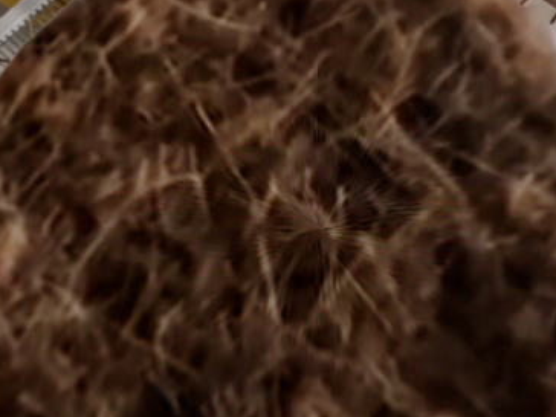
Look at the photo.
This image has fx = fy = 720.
Judging by eye, the spot at pixel (71, 48) is three inches from the camera.
The z-distance from the camera to the spot at pixel (214, 136) is three inches.
As the crow flies, the spot at pixel (307, 368) to the spot at pixel (182, 165) is one inch.
The vector from the spot at pixel (457, 300) to the spot at pixel (100, 67) has a length of two inches.
From where the picture was taken, the spot at pixel (457, 300) is about three inches away.
The photo places the spot at pixel (307, 344) at a depth of three inches.
